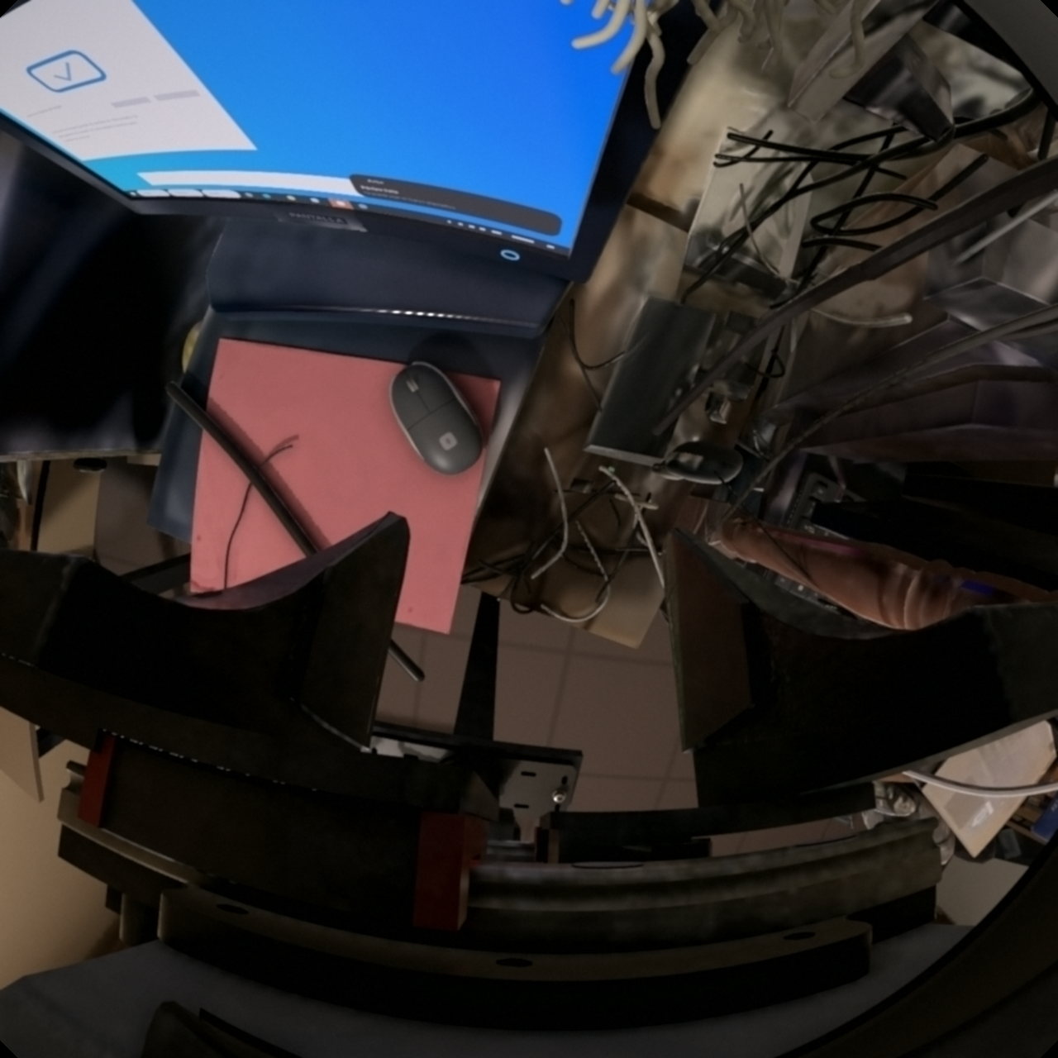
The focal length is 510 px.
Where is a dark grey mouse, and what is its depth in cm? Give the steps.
Pixel: (421, 412)
Edges: (406, 438), (465, 399)
Size in the image = √((465 - 406)² + (438 - 399)²) = 71 px
True size ≈ 5.4 cm
Depth = focal length · true size / size in the image = 510 · 5.4 / 71 = 38.8 cm
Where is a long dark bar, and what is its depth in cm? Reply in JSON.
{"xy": [193, 409], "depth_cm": 37.6}
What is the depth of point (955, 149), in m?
0.175
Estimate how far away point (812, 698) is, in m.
0.065
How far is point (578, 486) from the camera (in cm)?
50.7
